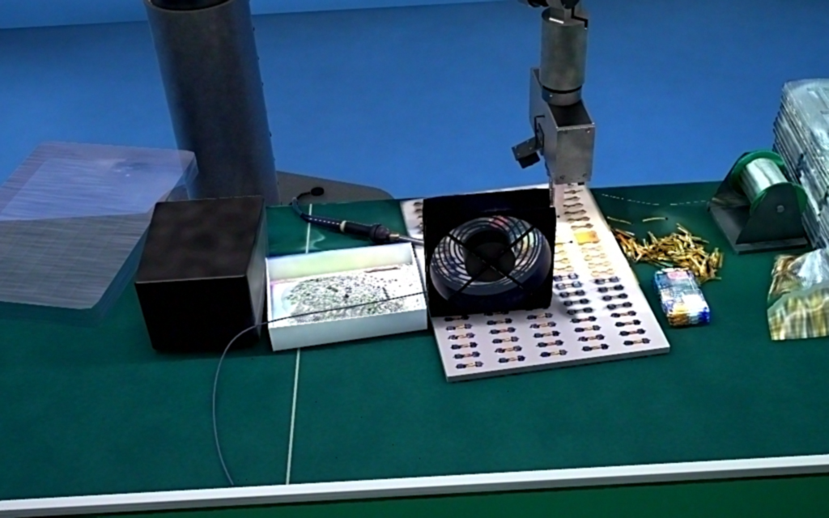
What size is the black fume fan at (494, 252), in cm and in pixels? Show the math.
Physical size: about 14.0 cm
Edge pixels: (424, 258), (554, 247)
Size in pixels = sqrt((554 - 424)^2 + (258 - 247)^2) = 130 px
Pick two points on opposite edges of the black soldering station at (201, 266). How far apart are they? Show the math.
Physical size: about 17.6 cm
Edge pixels: (197, 199), (206, 347)
Size in pixels = sqrt((206 - 197)^2 + (347 - 199)^2) = 148 px
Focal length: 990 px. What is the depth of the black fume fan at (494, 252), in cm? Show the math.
Distance = focal length * physical size / size in pixels = 990 * 14.0 / 130 = 106.6 cm
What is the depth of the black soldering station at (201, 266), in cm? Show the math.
Distance = focal length * physical size / size in pixels = 990 * 17.6 / 148 = 117.7 cm
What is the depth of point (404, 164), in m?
2.79
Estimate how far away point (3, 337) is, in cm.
112.5
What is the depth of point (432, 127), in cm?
294.3
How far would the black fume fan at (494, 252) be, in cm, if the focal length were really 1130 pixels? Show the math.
Distance = focal length * physical size / size in pixels = 1130 * 14.0 / 130 = 121.7 cm
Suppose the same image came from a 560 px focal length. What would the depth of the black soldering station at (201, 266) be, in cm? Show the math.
Distance = focal length * physical size / size in pixels = 560 * 17.6 / 148 = 66.6 cm
